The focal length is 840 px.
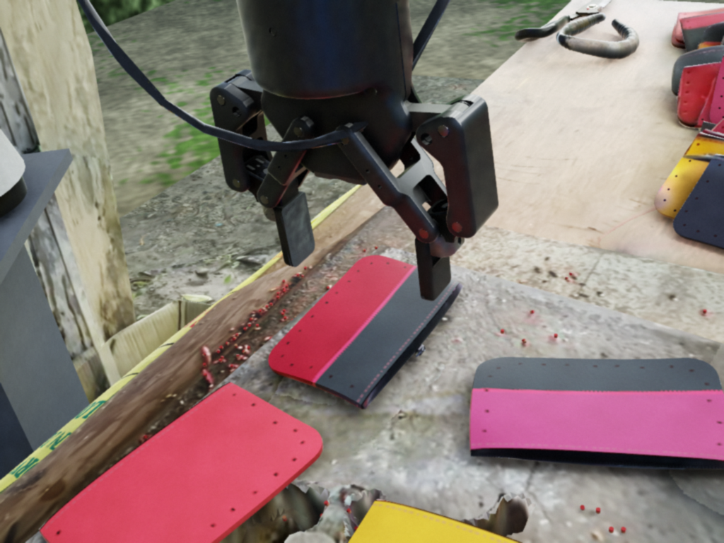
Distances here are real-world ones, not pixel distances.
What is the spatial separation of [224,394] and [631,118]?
0.486 m

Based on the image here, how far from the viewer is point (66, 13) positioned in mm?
1391

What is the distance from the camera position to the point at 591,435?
37.0cm

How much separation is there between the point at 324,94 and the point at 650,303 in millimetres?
253

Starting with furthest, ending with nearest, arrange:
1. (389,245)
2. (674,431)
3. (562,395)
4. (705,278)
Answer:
(389,245) > (705,278) > (562,395) > (674,431)

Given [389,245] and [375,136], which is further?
[389,245]

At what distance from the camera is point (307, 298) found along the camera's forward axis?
0.548 m

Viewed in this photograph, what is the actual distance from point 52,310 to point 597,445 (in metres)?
1.257

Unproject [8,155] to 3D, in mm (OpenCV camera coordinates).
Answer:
(-291, -96, 696)

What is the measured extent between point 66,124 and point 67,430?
3.433 feet

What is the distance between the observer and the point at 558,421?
0.381 metres

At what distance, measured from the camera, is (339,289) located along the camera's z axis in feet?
1.612

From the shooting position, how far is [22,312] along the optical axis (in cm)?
78.1

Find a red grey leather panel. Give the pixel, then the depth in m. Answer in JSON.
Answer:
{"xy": [366, 319], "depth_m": 0.460}

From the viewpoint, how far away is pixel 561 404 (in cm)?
39.1

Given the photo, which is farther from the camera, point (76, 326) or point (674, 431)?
point (76, 326)

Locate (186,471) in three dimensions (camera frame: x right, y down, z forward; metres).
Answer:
(-0.080, 0.091, 0.384)

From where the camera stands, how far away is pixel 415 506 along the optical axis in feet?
1.185
